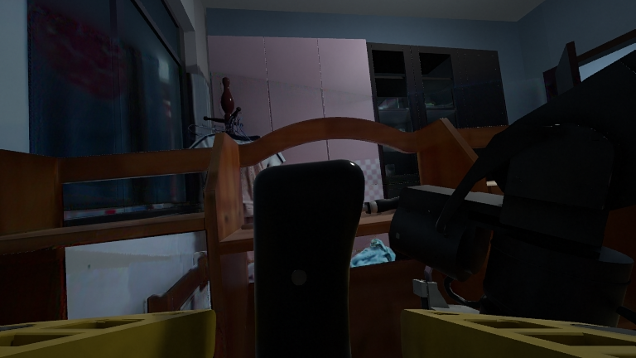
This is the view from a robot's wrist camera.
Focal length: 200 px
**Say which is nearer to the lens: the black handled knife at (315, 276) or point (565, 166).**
The black handled knife at (315, 276)

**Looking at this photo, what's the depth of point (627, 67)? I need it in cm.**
8.7 cm

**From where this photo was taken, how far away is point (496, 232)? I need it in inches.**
5.5 in

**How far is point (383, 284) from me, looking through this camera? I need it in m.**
0.349 m

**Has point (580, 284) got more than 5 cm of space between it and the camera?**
Yes

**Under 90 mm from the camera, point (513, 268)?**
No

